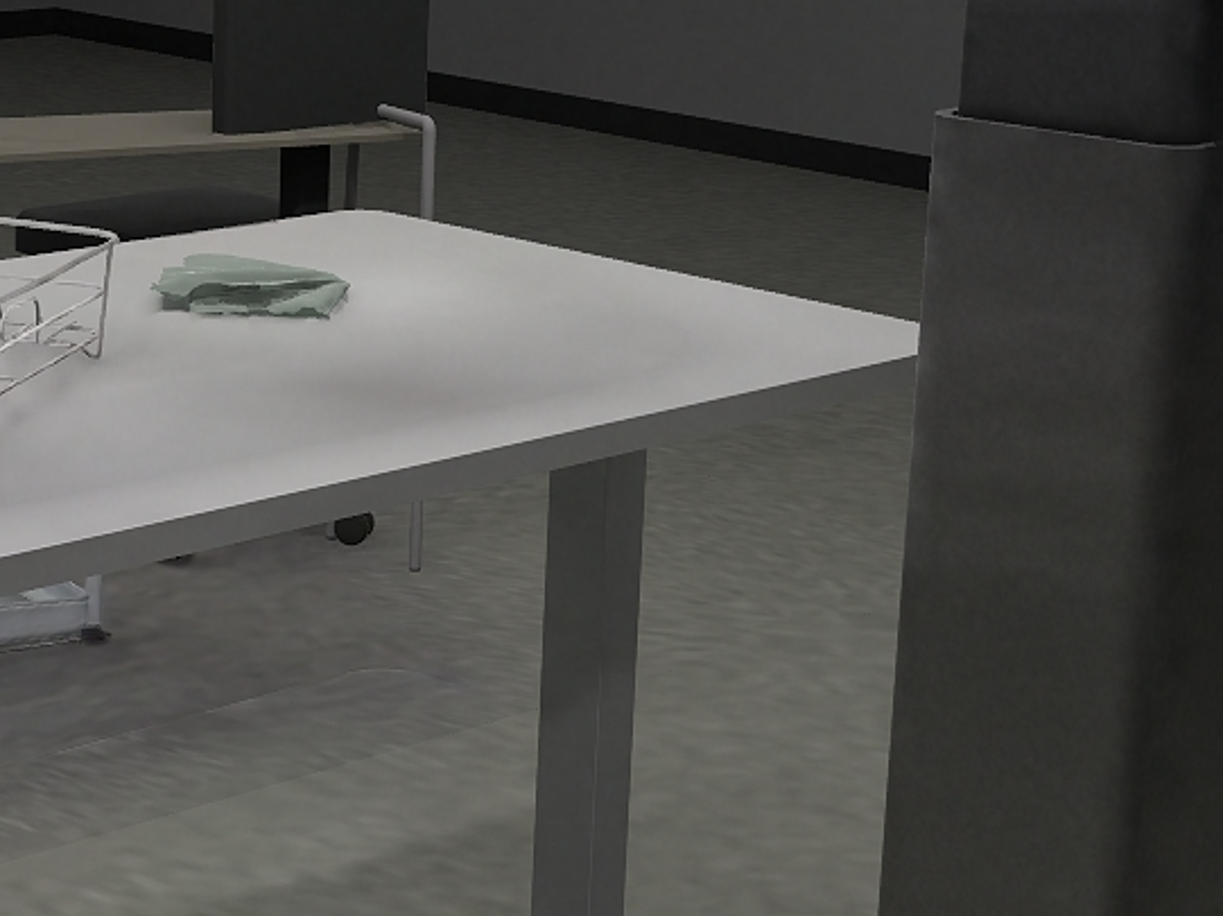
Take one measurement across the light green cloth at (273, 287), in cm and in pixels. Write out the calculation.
Physical size ≈ 14.7 cm
Edge pixels: (160, 278), (345, 293)
Size in pixels = √((345 − 160)² + (293 − 278)²) = 186 px
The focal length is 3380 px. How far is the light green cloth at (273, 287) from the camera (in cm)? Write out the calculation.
Depth = focal length × physical size ÷ size in pixels = 3380 × 14.7 ÷ 186 = 267.1 cm
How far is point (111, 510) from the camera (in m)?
2.076
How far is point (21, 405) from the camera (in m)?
2.331
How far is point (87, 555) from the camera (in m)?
2.018
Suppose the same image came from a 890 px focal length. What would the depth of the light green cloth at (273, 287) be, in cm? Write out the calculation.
Depth = focal length × physical size ÷ size in pixels = 890 × 14.7 ÷ 186 = 70.3 cm
